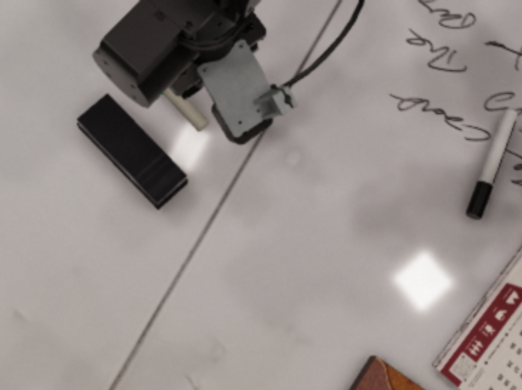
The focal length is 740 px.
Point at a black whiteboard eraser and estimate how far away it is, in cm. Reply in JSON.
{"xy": [125, 145], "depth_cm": 76.7}
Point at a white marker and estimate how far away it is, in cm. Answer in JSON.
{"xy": [491, 170], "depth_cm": 85.7}
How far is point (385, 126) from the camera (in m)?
0.861
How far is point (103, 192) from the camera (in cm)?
79.6
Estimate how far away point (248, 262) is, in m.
0.815
